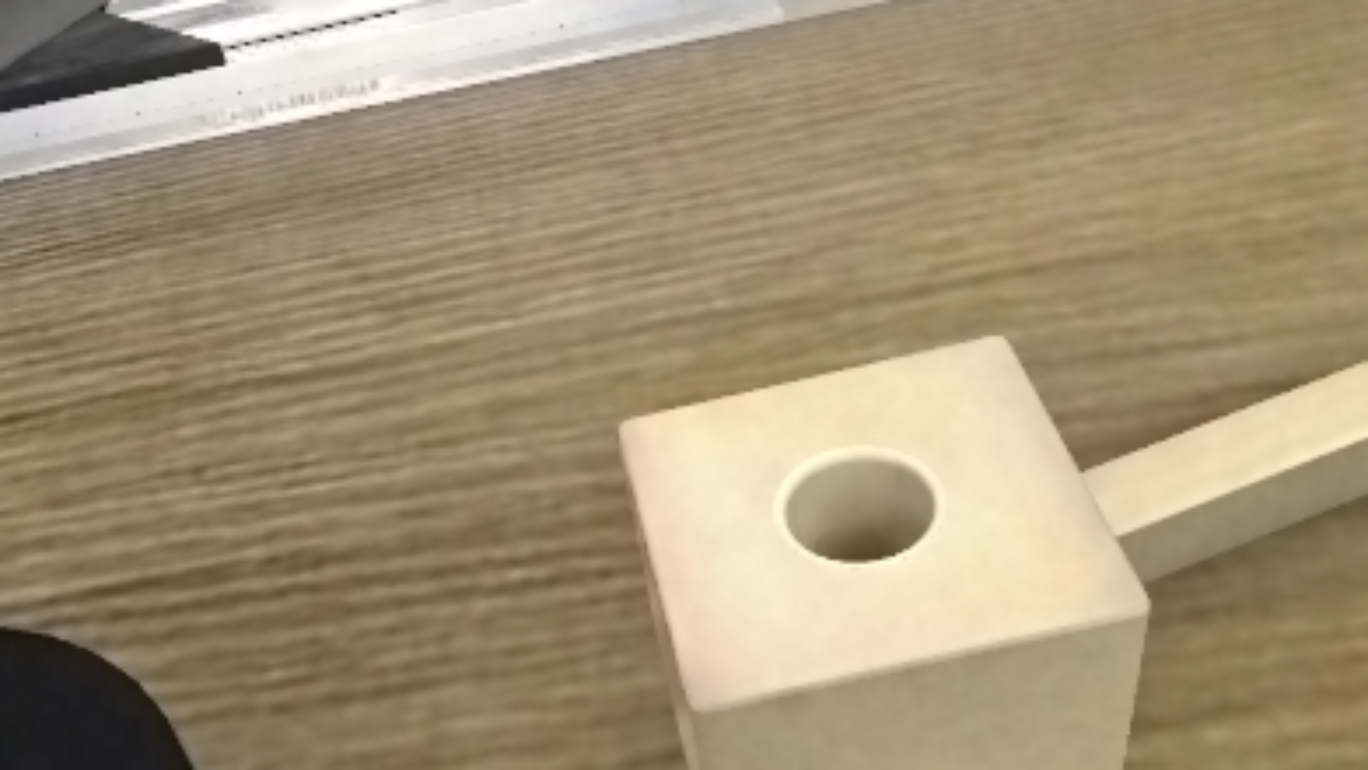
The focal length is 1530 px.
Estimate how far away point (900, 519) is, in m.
0.11
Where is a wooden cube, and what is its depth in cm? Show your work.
Location: (974, 729)
Opposite edges: (669, 684), (1137, 576)
Size in pixels = √((1137 - 669)² + (684 - 576)²) = 480 px
Real size ≈ 3.0 cm
Depth = focal length × real size / size in pixels = 1530 × 3.0 / 480 = 9.6 cm
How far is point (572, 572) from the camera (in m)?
0.19
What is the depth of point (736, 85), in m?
0.25
